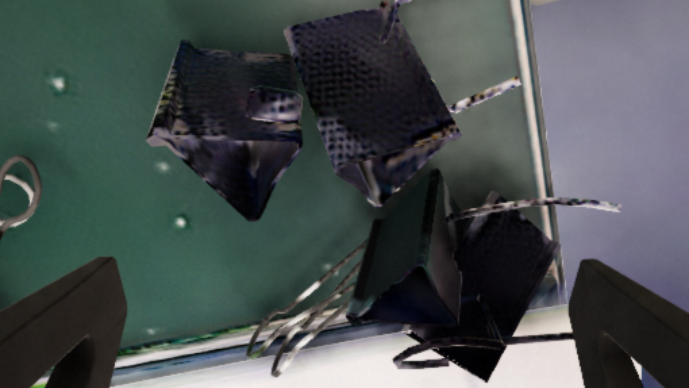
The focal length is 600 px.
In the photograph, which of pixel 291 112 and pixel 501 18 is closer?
pixel 291 112

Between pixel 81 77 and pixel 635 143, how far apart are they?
1.016m

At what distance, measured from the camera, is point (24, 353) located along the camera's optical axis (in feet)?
0.283

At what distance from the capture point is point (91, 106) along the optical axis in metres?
0.191

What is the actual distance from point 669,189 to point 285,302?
103.7 cm

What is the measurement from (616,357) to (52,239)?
7.51 inches

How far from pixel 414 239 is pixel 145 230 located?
0.101 m

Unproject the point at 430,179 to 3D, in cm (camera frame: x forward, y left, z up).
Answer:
(19.3, -2.8, 0.5)

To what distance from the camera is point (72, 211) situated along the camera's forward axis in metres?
0.213

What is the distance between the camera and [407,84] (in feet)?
0.500

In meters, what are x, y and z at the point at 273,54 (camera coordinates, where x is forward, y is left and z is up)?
(0.173, 0.020, 0.040)

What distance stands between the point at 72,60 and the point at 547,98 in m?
0.901

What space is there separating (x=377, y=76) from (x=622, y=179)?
1.026 metres

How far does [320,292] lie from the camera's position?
0.757 feet

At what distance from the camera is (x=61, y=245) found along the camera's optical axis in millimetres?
222

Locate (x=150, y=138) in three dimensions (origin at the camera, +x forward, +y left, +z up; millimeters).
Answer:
(129, 40, 12)

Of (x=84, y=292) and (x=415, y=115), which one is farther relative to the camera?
(x=415, y=115)

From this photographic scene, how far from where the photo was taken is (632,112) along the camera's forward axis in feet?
3.210

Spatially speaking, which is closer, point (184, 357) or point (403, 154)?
point (403, 154)

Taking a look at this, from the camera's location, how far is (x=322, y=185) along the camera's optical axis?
204mm

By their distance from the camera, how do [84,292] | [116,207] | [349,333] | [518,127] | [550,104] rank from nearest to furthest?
[84,292]
[518,127]
[116,207]
[349,333]
[550,104]

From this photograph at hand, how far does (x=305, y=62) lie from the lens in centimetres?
15.9

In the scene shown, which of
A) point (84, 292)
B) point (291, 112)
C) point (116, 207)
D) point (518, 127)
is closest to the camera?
point (84, 292)
